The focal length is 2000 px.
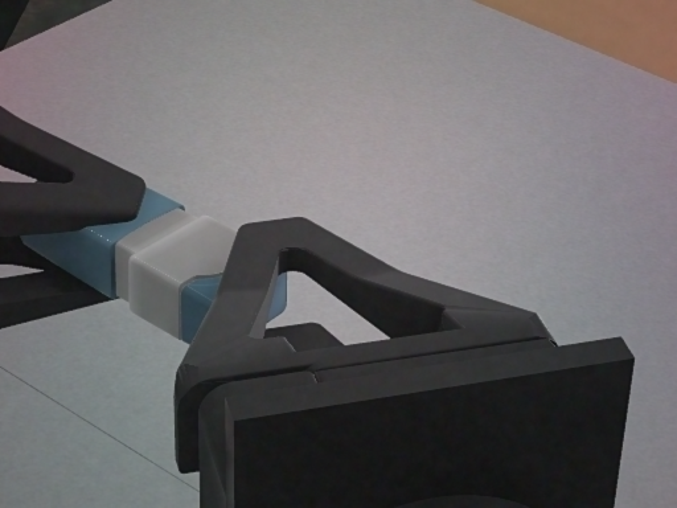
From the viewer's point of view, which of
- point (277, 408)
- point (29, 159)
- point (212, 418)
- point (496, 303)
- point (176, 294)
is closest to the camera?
point (277, 408)

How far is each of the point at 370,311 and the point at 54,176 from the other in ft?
0.296

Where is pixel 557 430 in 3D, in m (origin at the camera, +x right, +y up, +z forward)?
(0.035, -0.028, 0.321)

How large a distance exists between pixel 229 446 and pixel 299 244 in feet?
0.312

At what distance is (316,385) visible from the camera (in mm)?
309

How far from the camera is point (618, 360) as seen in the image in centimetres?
31.6

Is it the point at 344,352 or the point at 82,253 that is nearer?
the point at 344,352

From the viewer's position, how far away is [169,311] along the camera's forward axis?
413 millimetres

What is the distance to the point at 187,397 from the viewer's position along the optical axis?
1.098 ft

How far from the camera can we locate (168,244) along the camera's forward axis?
41.9 cm

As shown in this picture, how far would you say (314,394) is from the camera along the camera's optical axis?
30.7 cm

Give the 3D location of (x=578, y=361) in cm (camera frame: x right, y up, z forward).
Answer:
(3.8, -1.7, 31.5)

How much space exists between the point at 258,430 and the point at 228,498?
18 mm

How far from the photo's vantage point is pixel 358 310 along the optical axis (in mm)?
385

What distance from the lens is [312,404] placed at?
1.000 ft

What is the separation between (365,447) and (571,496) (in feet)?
0.132

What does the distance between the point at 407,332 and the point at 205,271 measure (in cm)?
5.6

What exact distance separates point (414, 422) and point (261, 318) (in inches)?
2.66

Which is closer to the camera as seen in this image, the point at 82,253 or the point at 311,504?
the point at 311,504

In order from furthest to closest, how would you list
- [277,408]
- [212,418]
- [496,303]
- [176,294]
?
1. [176,294]
2. [496,303]
3. [212,418]
4. [277,408]

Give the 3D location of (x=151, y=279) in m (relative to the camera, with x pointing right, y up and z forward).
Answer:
(-0.039, -0.005, 0.412)

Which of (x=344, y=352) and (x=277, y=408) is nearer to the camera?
(x=277, y=408)

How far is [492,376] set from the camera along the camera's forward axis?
312 millimetres
